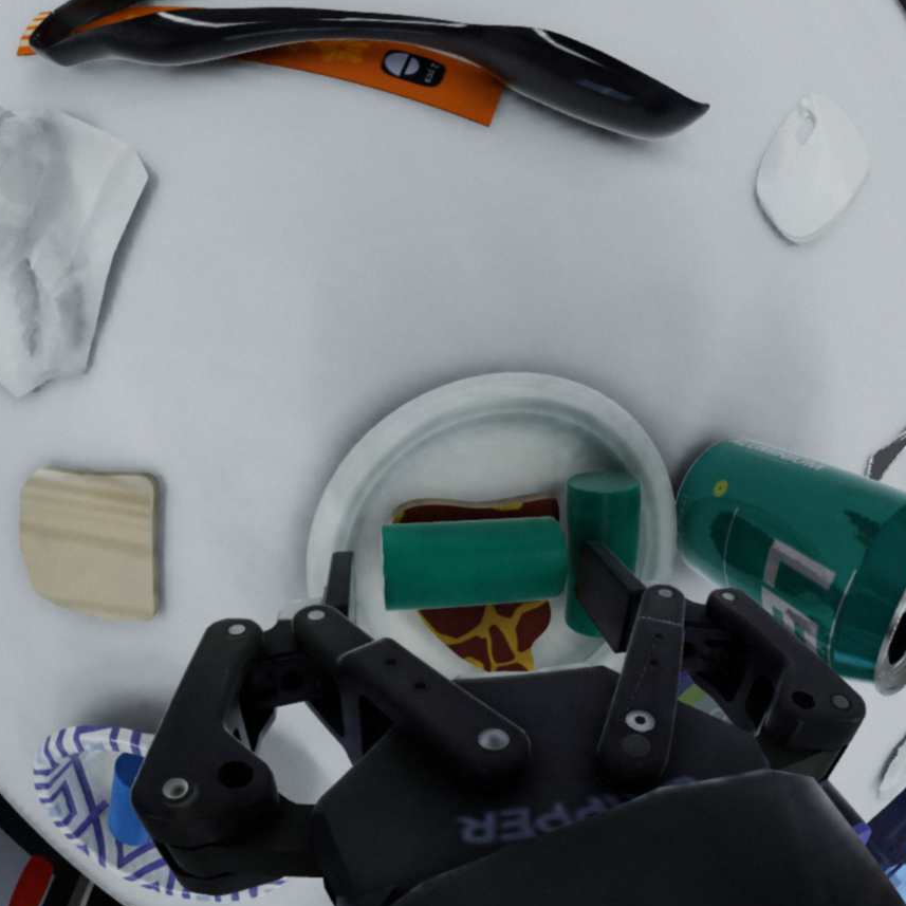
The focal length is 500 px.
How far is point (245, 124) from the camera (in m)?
0.144
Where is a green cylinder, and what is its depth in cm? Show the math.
Location: (479, 558)
Edge pixels: (381, 567), (567, 558)
Span in pixels = sqrt((567 - 381)^2 + (567 - 558)^2) = 186 px
True span ≈ 6.1 cm
Distance = focal length * true span / span in pixels = 500 * 6.1 / 186 = 16.4 cm
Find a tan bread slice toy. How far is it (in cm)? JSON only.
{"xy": [93, 520], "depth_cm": 17.8}
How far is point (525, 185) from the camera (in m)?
0.157
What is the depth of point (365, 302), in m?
0.168
